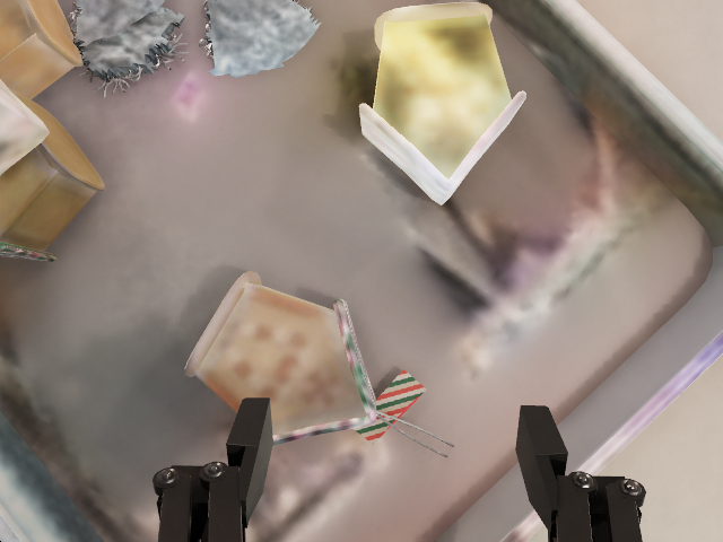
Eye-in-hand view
the house @ (460, 103) ahead of fingertips along the approach axis ... 149 mm
the house ornament @ (260, 332) offset from the fingertips along pointing direction ... 99 mm
hand move to pixel (495, 541) ... right 45 mm, down 105 mm, forward 61 mm
